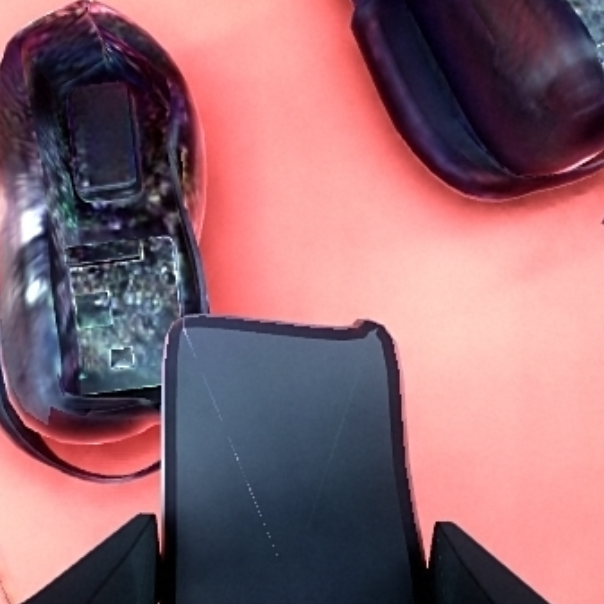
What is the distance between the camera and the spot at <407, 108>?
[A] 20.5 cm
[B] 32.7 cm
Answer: [A] 20.5 cm
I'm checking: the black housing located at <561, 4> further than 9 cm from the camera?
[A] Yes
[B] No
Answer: [A] Yes
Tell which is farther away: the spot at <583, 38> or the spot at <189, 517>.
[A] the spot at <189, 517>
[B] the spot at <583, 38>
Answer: [B] the spot at <583, 38>
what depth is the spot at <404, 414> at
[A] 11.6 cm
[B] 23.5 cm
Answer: [A] 11.6 cm
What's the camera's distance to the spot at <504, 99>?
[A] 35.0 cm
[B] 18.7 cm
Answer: [B] 18.7 cm
